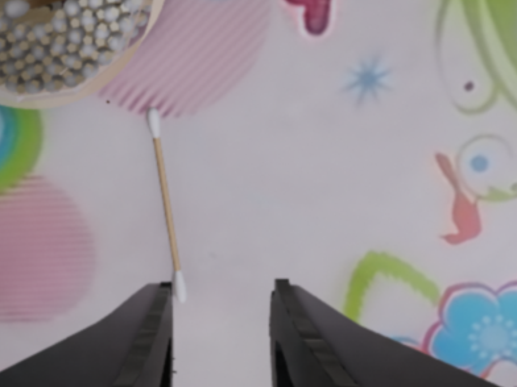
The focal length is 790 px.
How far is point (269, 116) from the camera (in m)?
0.246
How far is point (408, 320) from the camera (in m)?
0.269
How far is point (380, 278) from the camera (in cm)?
26.4
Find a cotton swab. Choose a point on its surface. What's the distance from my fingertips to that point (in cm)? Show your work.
Where the fingertips would meet: pixel (221, 308), depth ≈ 15.8 cm
Cotton swab: pixel (156, 124), depth ≈ 24.5 cm
Forward = object depth - fingertip depth = 24.5 - 15.8 = 8.7 cm
Right of the fingertips ≈ -1.8 cm
Down from the fingertips ≈ -4.8 cm
Total distance = √(forward² + right² + down²) = √(8.7² + (-1.8)² + (-4.8)²) = 10.1 cm
